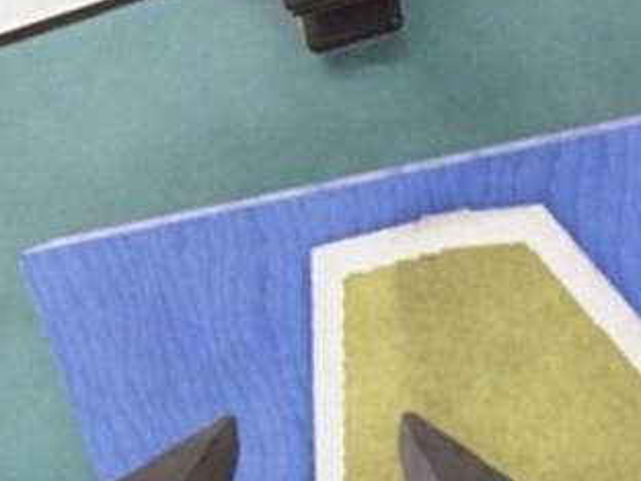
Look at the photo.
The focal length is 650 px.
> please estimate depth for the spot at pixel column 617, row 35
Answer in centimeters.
21.3 centimeters
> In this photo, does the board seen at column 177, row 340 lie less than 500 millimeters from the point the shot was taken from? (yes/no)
yes
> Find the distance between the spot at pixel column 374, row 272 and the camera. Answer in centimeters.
16.9 centimeters
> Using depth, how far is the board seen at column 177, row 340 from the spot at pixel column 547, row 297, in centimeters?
10.5 centimeters
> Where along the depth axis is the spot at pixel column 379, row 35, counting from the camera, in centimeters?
21.5 centimeters
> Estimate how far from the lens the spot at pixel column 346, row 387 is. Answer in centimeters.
17.8 centimeters
